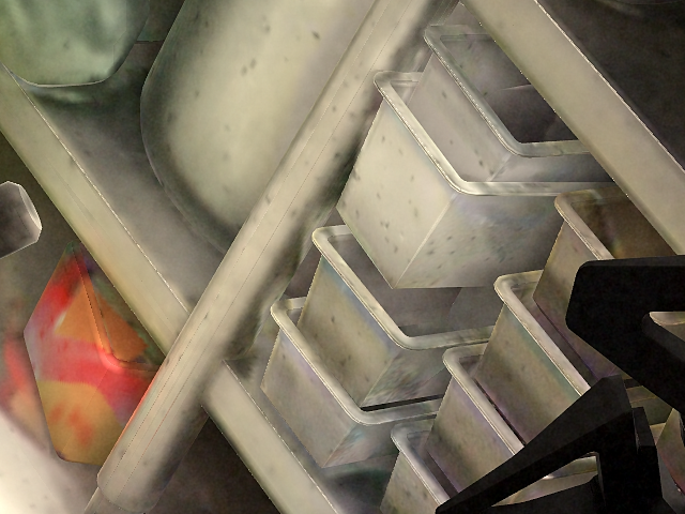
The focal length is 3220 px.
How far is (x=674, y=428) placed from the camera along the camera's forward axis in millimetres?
1831

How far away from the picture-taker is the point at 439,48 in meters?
1.89

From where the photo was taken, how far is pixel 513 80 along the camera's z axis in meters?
1.98

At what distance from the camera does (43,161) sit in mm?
2179

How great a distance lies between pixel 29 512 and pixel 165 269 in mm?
193

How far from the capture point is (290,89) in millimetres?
2074

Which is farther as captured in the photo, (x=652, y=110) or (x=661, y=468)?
(x=652, y=110)

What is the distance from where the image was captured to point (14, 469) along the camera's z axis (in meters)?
2.18

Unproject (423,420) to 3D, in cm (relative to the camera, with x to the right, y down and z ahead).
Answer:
(5.0, 10.2, 200.5)

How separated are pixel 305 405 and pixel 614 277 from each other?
4.609 feet

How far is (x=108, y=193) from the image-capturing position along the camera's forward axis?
2.14 metres

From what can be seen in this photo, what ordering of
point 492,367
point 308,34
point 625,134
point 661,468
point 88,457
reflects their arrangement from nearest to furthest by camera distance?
point 661,468 → point 625,134 → point 492,367 → point 308,34 → point 88,457

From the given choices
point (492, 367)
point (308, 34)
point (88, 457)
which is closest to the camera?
point (492, 367)

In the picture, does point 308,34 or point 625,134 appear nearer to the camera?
point 625,134

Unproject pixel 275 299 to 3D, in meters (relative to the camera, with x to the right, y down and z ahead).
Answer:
(-0.043, 0.027, 2.045)

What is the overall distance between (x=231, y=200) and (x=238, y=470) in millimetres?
247

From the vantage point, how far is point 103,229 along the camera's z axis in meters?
2.14

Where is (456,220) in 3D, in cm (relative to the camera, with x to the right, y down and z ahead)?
(6.7, -2.2, 189.9)

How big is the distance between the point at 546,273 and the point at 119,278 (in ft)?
1.18

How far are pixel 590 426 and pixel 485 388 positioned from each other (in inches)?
33.06

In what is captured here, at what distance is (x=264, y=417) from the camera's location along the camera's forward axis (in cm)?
204.4

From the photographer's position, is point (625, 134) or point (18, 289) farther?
point (18, 289)

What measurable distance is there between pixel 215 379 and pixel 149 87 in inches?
9.50
